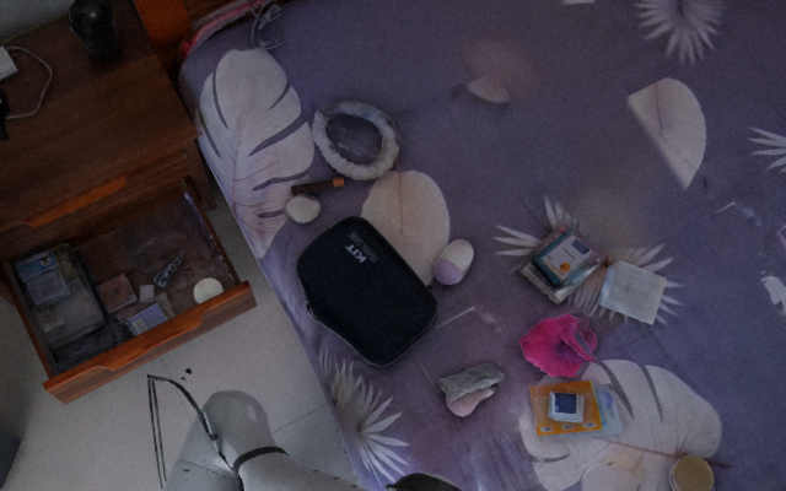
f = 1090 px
the black zip case near [351, 252] span across (centimetres):
19
the black zip case near [351, 252] span (centimetres):
27
the black zip case near [351, 252] z distance from camera (centimetres):
203
